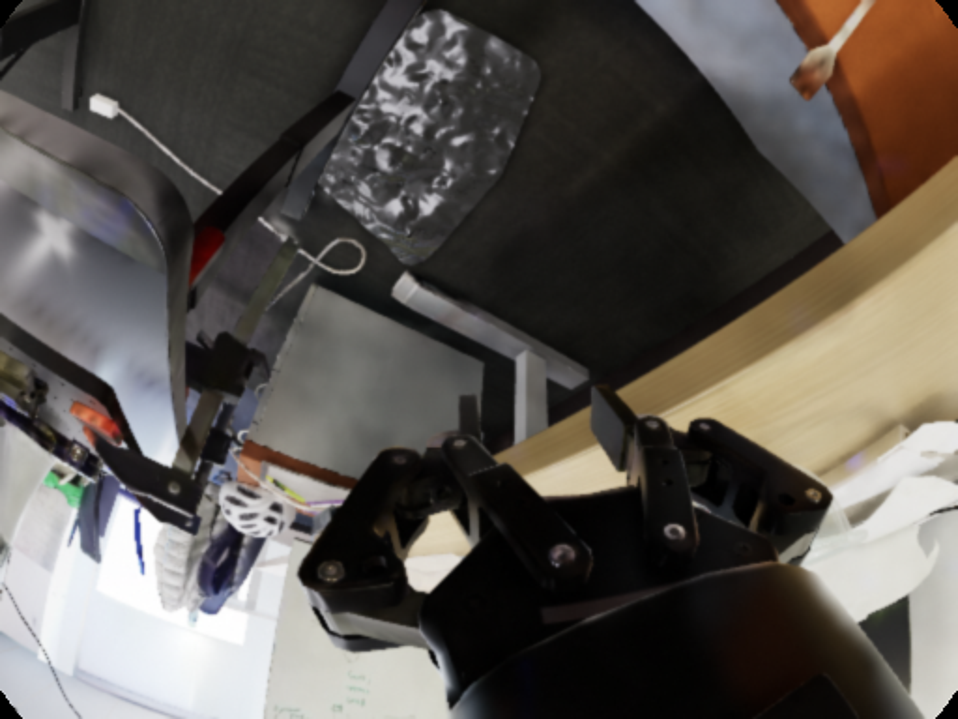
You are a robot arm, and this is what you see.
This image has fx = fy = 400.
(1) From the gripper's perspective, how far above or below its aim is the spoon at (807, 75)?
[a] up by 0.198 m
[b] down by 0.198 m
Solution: a
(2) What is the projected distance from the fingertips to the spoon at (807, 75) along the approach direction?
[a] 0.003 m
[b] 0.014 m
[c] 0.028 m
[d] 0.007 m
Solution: c
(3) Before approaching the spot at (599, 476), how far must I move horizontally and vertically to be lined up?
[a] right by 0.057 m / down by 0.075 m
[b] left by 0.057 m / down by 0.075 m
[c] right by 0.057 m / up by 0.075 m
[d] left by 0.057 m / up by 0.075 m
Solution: a
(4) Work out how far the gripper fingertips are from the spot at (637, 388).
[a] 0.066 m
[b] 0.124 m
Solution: a
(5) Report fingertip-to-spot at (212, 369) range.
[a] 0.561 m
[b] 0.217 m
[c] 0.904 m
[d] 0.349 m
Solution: b
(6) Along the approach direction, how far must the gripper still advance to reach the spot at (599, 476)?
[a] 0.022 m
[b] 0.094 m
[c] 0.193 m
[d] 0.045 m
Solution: d
